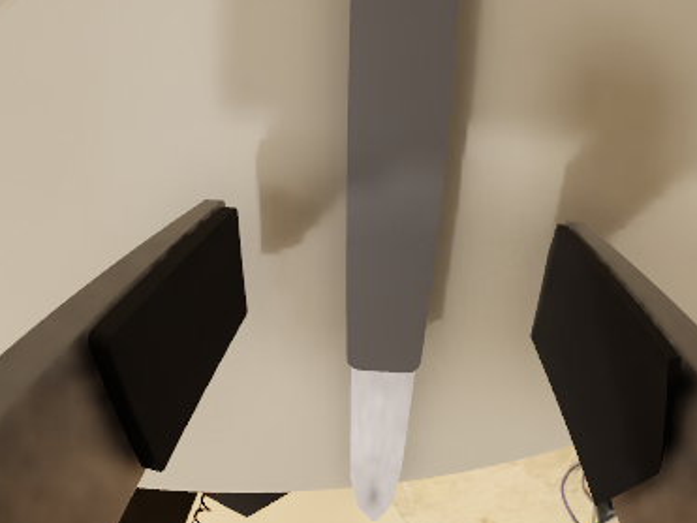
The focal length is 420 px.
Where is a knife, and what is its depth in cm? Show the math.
Position in the image: (386, 181)
Endpoints: (347, 194), (441, 197)
Apparent size = √((441 - 347)² + (197 - 194)²) = 94 px
Actual size ≈ 1.6 cm
Distance from the camera = focal length × actual size / apparent size = 420 × 1.6 / 94 = 7.1 cm
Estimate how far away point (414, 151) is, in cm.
7.1
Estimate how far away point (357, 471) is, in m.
0.11
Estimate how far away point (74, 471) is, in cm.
3.1
